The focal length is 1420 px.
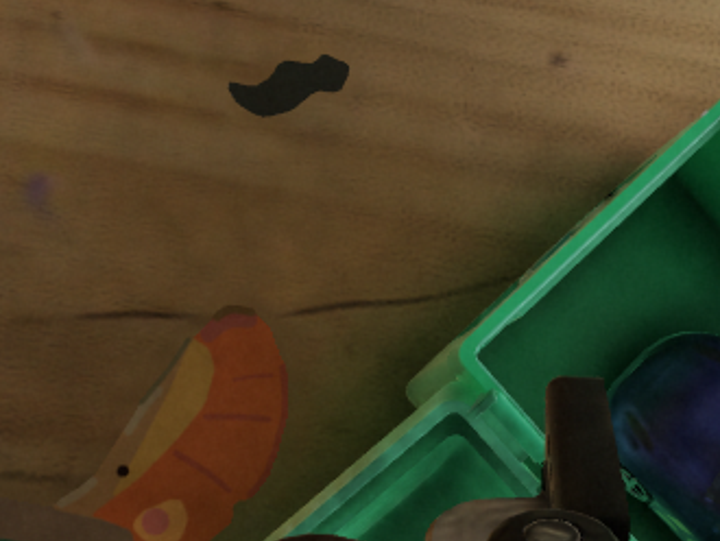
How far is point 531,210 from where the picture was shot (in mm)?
268

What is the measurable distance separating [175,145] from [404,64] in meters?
0.045

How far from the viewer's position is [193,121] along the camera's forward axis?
25.7 cm

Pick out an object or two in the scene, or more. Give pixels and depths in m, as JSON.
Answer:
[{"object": "blue toy car", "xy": [686, 461], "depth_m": 0.247}]

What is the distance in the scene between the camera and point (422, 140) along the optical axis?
10.46 inches

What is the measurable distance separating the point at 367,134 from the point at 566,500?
0.458 ft

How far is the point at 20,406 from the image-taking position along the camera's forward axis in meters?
0.245

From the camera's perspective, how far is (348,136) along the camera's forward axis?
263mm

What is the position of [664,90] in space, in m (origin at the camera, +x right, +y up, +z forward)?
(0.060, 0.036, 0.277)

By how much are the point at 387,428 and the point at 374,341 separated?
16 millimetres

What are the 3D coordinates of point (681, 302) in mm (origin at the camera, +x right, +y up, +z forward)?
(62, -6, 269)

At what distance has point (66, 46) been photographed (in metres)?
0.255

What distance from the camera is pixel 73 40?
25.5 centimetres

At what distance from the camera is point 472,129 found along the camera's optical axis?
26.8 cm

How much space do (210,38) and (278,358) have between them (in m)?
0.059
